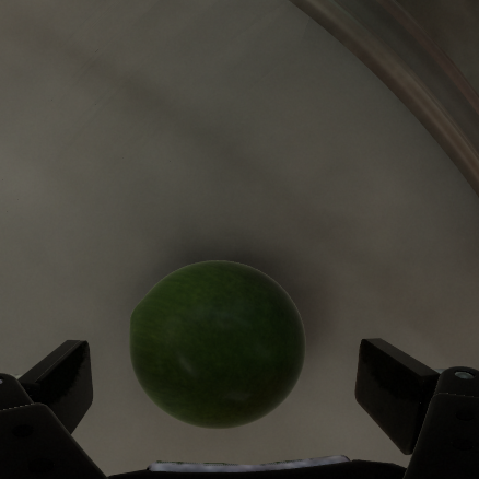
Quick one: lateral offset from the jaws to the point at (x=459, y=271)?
Right by 12.1 cm.
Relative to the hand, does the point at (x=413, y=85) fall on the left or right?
Right.
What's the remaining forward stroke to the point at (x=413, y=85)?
0.7 cm.
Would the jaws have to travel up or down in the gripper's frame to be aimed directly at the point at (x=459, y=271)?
Up.
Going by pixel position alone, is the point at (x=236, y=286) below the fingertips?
No.
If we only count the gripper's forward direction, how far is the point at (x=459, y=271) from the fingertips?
3.1 cm.
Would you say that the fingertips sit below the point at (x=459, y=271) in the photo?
Yes.
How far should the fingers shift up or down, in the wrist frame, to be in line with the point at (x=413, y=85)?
Up by 10.6 cm.
